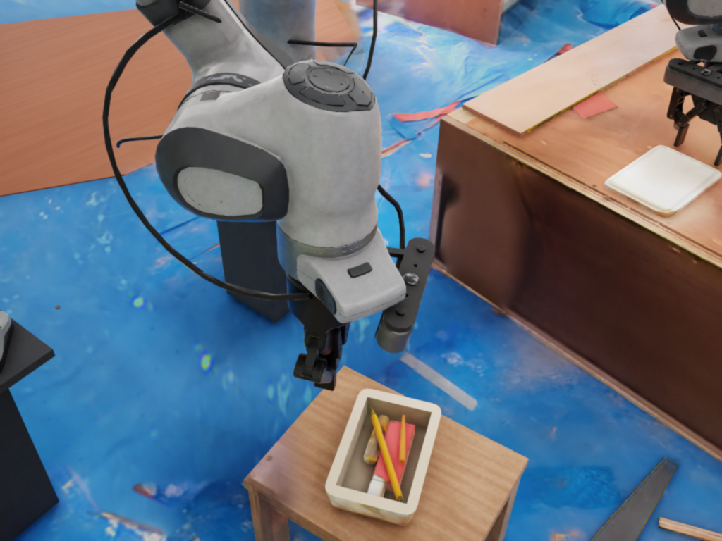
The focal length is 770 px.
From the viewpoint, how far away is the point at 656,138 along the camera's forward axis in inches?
52.85

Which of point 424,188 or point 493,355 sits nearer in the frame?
point 493,355

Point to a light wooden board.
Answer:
(577,85)

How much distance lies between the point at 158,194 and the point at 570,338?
96.1cm

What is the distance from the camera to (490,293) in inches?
59.13

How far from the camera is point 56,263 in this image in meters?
1.577

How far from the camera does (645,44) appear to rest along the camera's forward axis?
1.594m

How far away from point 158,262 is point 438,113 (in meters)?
0.865

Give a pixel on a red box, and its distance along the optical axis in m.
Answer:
(389, 437), 0.996 m

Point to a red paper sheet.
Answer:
[586, 107]

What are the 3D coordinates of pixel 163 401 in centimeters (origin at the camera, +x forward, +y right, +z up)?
(131.8, -33.6, -22.5)

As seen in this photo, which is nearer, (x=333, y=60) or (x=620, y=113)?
(x=620, y=113)

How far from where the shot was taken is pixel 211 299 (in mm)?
1505

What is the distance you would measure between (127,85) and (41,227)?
62.0cm

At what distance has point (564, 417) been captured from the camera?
4.290 ft

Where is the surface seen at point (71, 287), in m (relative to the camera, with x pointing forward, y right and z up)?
(1.525, -0.572, -0.033)

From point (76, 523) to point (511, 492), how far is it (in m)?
0.642

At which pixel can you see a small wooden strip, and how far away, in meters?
(678,530), 1.149 meters

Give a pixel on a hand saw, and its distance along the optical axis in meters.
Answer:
[638, 513], 1.163 meters

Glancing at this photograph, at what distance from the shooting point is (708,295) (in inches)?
44.42

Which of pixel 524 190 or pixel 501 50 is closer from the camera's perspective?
pixel 524 190

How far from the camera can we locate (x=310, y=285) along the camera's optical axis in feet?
2.153

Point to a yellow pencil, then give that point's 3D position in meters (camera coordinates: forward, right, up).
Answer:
[398,492], at (0.927, 0.045, -0.267)
